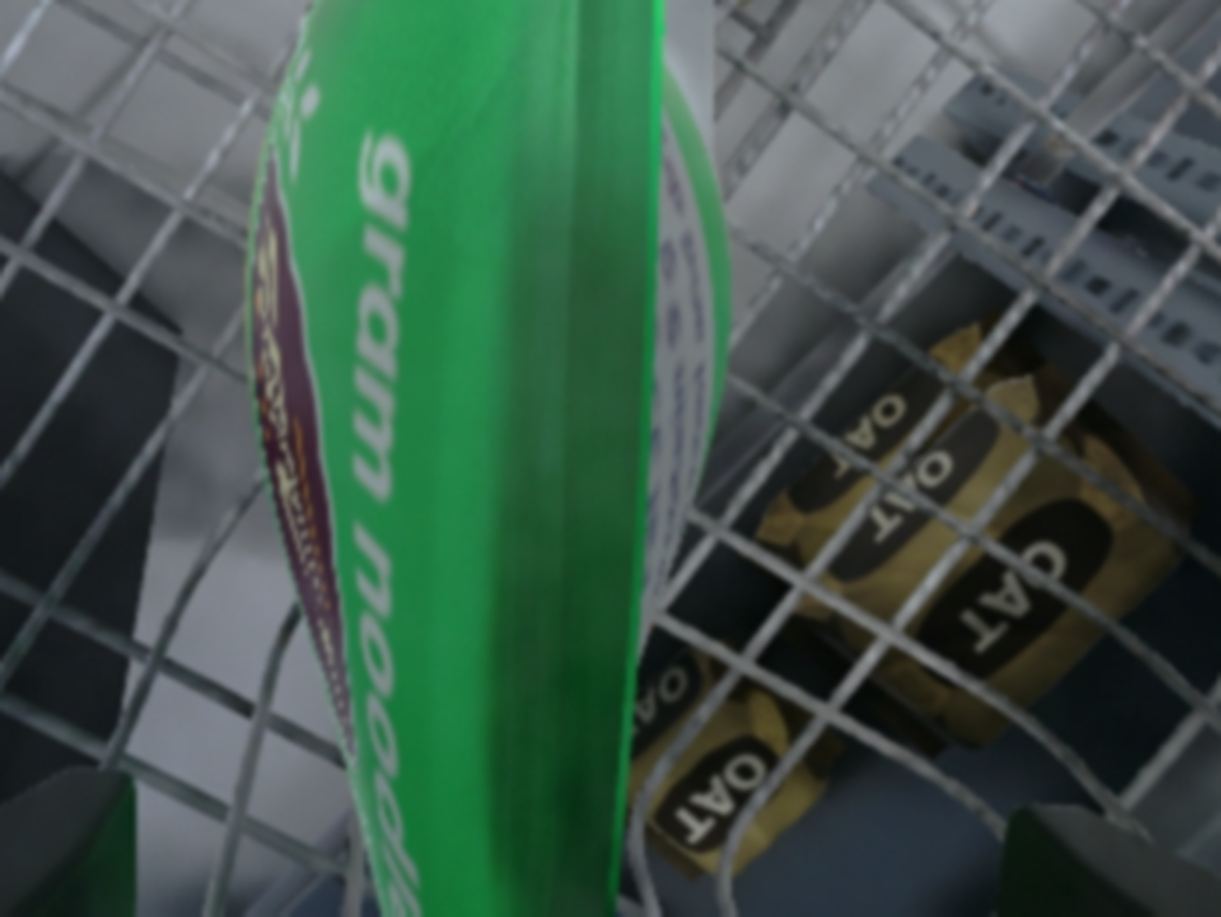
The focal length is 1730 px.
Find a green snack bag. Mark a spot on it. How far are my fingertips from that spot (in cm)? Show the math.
Where the fingertips would meet: at (565, 870), depth ≈ 10.7 cm
Green snack bag: at (495, 547), depth ≈ 14.2 cm
Ahead = object depth − fingertip depth = 14.2 − 10.7 = 3.5 cm
Right of the fingertips ≈ -0.3 cm
Down from the fingertips ≈ -1.5 cm
Straight-line distance = √(ahead² + right² + down²) = √(3.5² + (-0.3)² + (-1.5)²) = 3.8 cm
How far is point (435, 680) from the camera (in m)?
0.154
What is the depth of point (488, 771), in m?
0.146
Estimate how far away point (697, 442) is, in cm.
23.5
